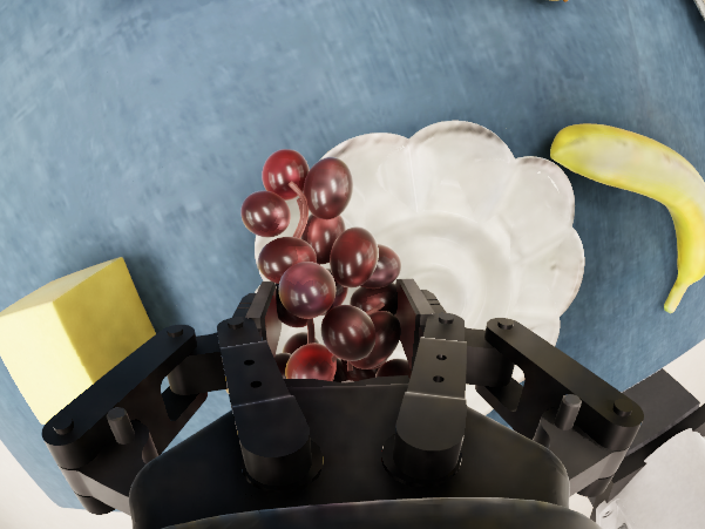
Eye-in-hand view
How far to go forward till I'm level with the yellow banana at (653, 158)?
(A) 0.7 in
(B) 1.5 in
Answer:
A
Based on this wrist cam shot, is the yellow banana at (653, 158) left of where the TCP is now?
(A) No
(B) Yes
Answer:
A
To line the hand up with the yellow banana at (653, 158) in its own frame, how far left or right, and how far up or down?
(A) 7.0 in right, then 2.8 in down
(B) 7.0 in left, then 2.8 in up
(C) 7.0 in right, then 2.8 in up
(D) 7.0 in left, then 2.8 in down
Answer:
C
